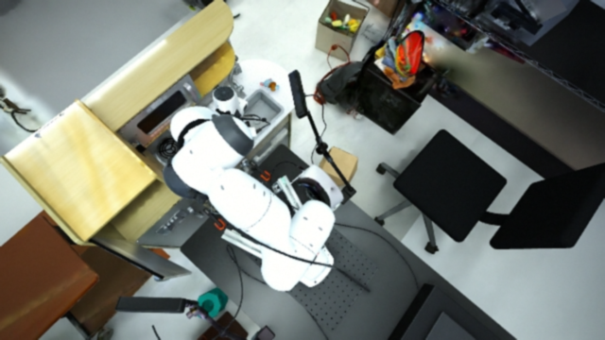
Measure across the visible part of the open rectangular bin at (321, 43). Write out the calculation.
Physical span ~ 29.2 cm
Opposite edges: (319, 18), (357, 34)
Span in the image = sqrt((357 - 319)**2 + (34 - 18)**2) = 41 px
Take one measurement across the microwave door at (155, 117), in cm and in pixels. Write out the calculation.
Physical span ~ 31.4 cm
Opposite edges: (128, 140), (195, 85)
Span in the image = sqrt((195 - 128)**2 + (140 - 85)**2) = 87 px
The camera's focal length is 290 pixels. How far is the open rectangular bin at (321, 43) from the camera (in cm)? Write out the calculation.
Depth = focal length * physical span / span in the image = 290 * 29.2 / 41 = 206.5 cm
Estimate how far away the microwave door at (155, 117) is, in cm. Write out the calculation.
Depth = focal length * physical span / span in the image = 290 * 31.4 / 87 = 104.7 cm
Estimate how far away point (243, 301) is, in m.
1.077
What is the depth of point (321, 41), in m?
2.114
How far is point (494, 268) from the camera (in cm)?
184.7
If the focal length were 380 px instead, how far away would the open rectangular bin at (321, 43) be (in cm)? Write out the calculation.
Depth = focal length * physical span / span in the image = 380 * 29.2 / 41 = 270.6 cm
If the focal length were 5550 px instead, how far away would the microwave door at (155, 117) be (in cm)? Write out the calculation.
Depth = focal length * physical span / span in the image = 5550 * 31.4 / 87 = 2003.1 cm
